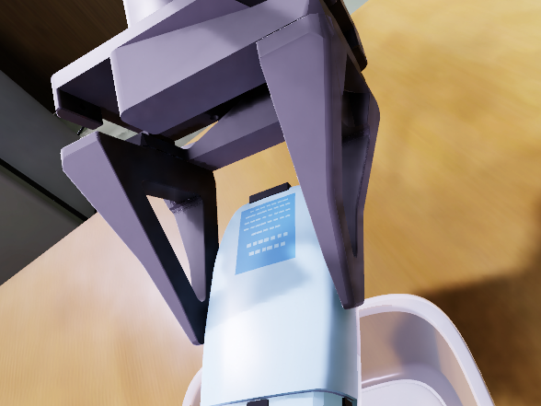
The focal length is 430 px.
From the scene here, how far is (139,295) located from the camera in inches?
12.02

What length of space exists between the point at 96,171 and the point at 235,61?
0.058 meters

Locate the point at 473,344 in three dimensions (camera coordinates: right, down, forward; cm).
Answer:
(8.8, 6.1, 17.8)

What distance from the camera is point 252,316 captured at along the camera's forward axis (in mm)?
135

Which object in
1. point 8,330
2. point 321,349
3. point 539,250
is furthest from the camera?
point 8,330

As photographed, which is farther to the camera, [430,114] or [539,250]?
[430,114]

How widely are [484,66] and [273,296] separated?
8.78 inches

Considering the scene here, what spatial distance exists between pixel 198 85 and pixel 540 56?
8.86 inches

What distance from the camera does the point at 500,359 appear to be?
0.557 feet

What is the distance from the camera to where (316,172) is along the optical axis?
0.386 feet

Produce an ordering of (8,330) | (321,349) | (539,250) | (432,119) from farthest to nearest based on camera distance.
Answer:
1. (8,330)
2. (432,119)
3. (539,250)
4. (321,349)

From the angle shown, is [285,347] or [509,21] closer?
[285,347]

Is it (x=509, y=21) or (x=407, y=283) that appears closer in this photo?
(x=407, y=283)

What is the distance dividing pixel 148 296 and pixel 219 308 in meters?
0.171

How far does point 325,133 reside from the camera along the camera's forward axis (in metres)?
0.115

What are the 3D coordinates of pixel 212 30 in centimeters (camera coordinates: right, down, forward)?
(-1.7, -5.0, 12.9)

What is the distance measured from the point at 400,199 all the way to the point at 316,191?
0.138 meters

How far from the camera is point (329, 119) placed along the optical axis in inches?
4.49

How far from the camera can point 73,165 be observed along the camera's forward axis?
14.3 cm

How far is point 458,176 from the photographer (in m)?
0.232

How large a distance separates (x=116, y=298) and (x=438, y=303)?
0.228 meters

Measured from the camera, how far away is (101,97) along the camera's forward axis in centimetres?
16.3

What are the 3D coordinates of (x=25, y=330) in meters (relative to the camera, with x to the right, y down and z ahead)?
(-0.199, 0.104, 0.349)
